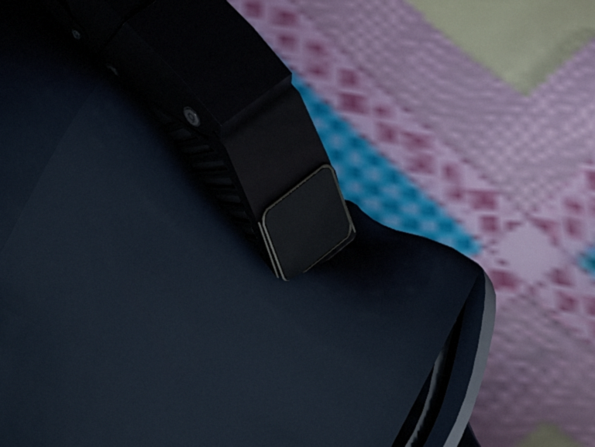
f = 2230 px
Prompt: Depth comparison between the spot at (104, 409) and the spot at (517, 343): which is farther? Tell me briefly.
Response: That would be the spot at (517, 343).

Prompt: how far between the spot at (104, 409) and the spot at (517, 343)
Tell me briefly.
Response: 24.1 cm or so.

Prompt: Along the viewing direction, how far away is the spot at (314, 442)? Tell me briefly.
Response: The spot at (314, 442) sits about 54.1 cm away.

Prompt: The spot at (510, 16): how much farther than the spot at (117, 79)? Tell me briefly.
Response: 24.9 cm more distance.

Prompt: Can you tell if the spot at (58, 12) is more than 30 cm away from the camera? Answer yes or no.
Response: yes

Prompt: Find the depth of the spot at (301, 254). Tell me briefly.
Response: Roughly 54.5 cm.

